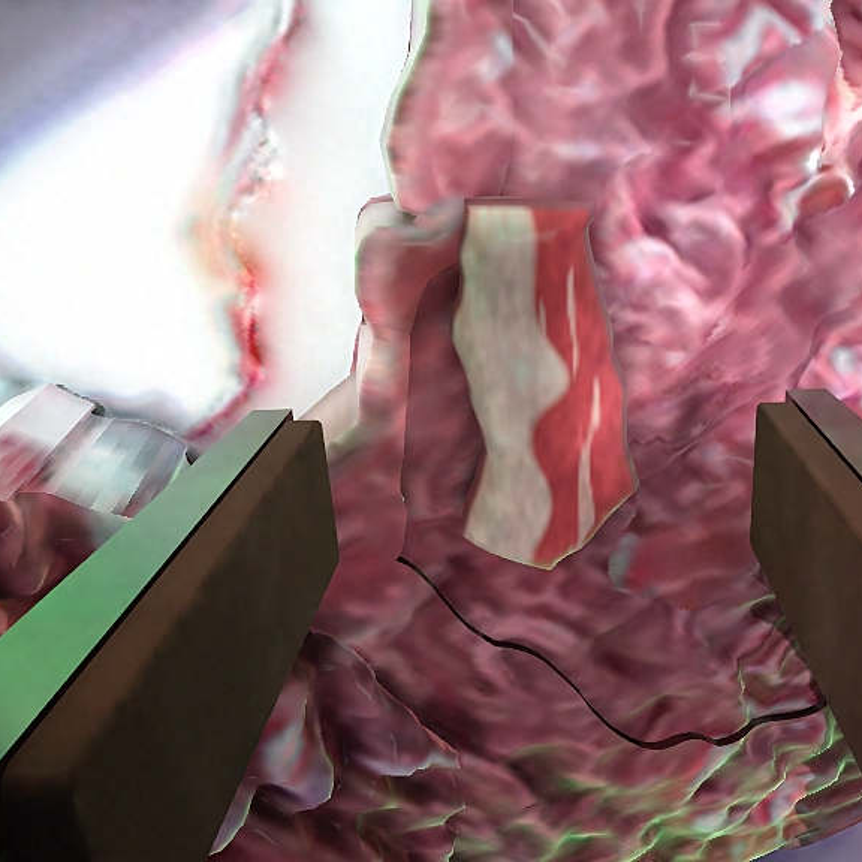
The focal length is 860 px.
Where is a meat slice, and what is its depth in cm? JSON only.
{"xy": [527, 292], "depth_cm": 11.0}
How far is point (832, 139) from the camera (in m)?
0.121
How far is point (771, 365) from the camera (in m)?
0.129
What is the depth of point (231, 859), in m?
0.139
